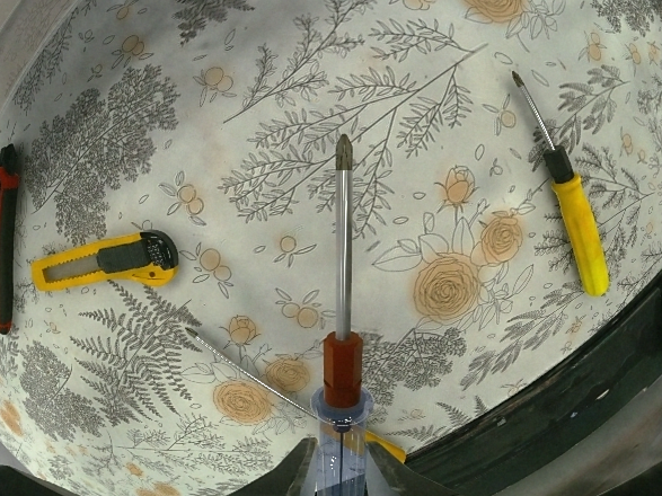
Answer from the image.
need to line the fingers up with the yellow-orange screwdriver located at 252,377, which way, left or right? Reply in plain English.
Answer:
In the photo, the yellow-orange screwdriver located at 252,377 is found to the left of the gripper.
How far do I need to slide sideways to line up with the yellow utility knife located at 142,254? Roughly is fine. Reply in plain English.
Answer:
The lateral offset of the yellow utility knife located at 142,254 from the gripper fingertips is 0.10 m left.
Work out how much the end effector should move sideways and vertically to point at the red utility knife located at 0,202. Roughly is fine. Reply in plain English.
Answer:
Lining up the fingers on the red utility knife located at 0,202 means moving them 0.22 m left and 0.09 m up.
